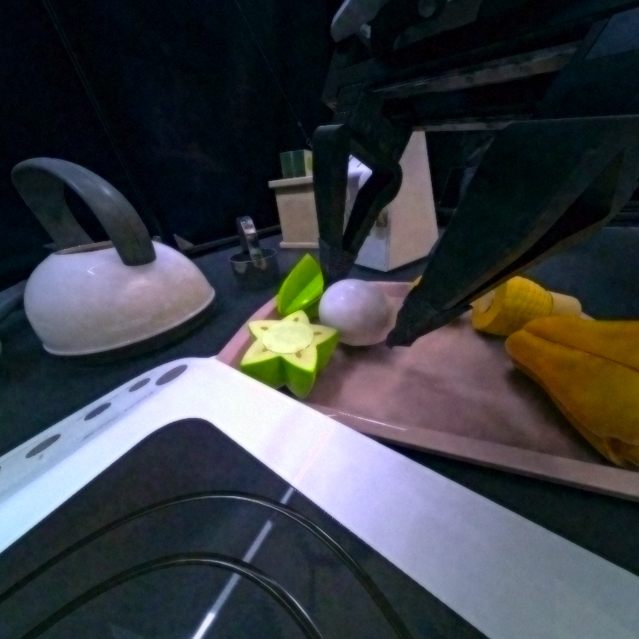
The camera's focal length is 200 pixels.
Q1. Roughly how far is the star fruit located at (276, 352) from the white kettle located at (102, 320) in the actual scene (cm)?
A1. 12.9 centimetres

Q2. Where along the depth axis is the spot at (406, 367), counting from the camera (cm)?
A2. 11.8 centimetres

Q3. Tell me the distance between the camera and the spot at (276, 37). [cm]
A3. 45.4 centimetres

